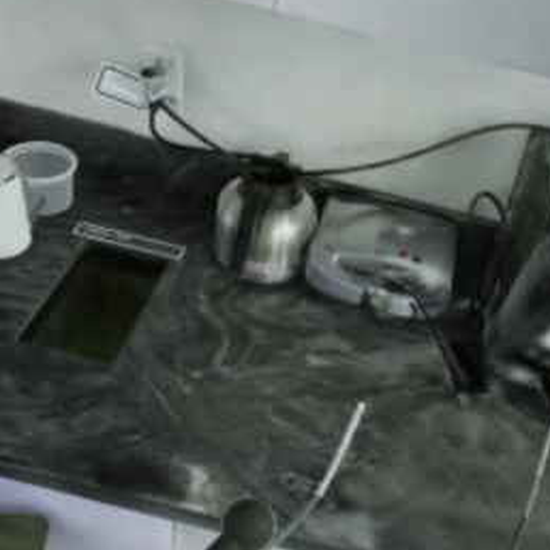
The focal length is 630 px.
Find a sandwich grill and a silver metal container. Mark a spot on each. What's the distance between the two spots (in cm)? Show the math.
Sandwich grill: at (382, 240), depth ≈ 100.8 cm
Silver metal container: at (255, 236), depth ≈ 95.8 cm
Offset across the image ≈ 19.7 cm
Depth offset = 100.8 − 95.8 = 5.0 cm
Straight-line distance = √(offset across the image² + depth offset²) = √(19.7² + 5.0²) = 20.3 cm
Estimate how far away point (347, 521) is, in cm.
76.1
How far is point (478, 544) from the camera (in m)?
0.768
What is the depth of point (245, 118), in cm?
106.3
